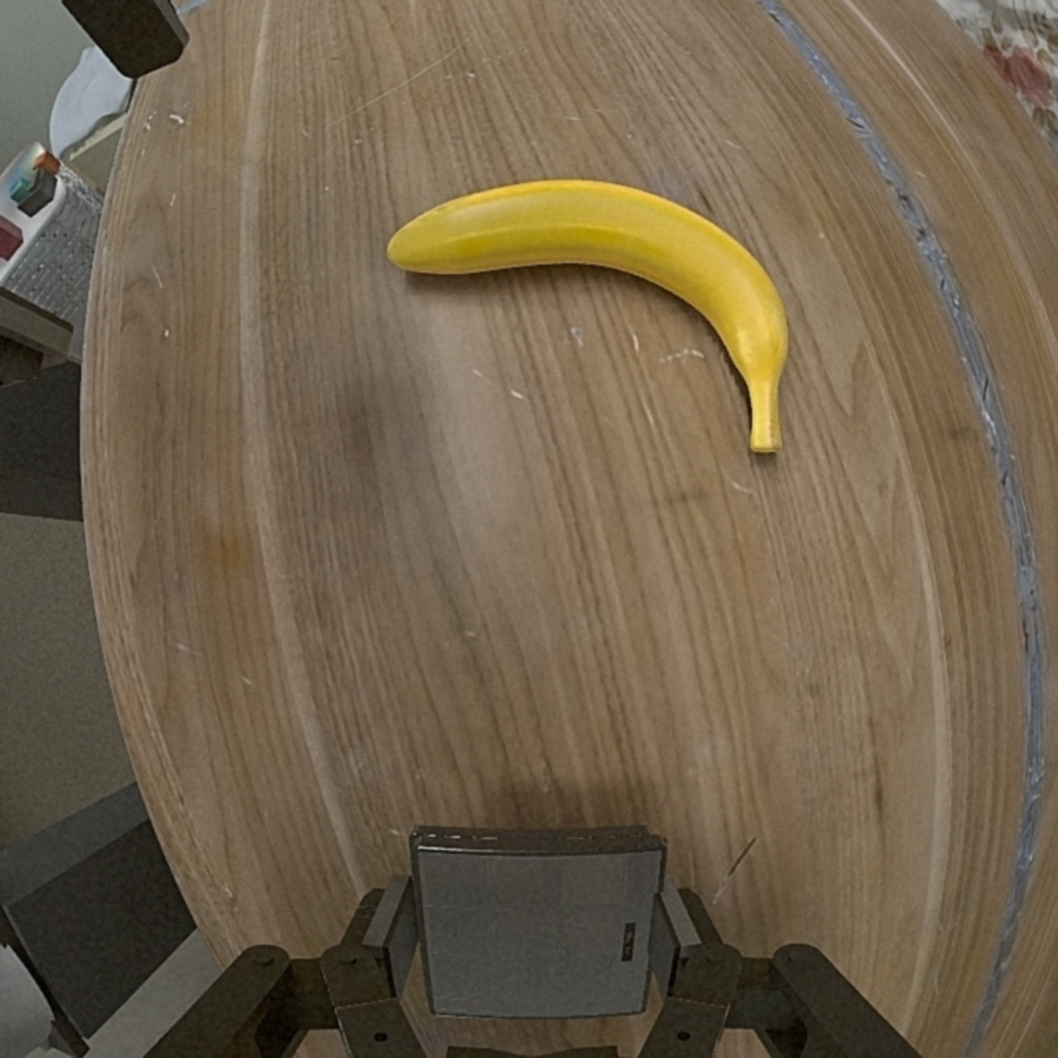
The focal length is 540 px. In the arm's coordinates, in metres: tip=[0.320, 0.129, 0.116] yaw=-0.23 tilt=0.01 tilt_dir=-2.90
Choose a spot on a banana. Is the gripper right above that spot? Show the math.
Banana: at (557, 212)
Where the gripper would land: (532, 810)
Offset right in the image: about 0.009 m
Offset up in the image: about 0.229 m
Image right, in the arm's axes = (cos(yaw), sin(yaw)) = (cos(-0.23), sin(-0.23)) = (0.974, -0.228)
Image up, in the arm's axes = (-sin(yaw), cos(yaw)) = (0.228, 0.974)
Move = offset right * image right + offset up * image up = 0.009 * (0.974, -0.228) + 0.229 * (0.228, 0.974) = (0.061, 0.221) m
Goal = tip + move = (0.320, 0.129) + (0.061, 0.221) = (0.381, 0.350) m
Length of the move = sqrt(0.061^2 + 0.221^2) = 0.229 m
Lined up (within 0.02 m)? 0.229 >= 0.02, so no
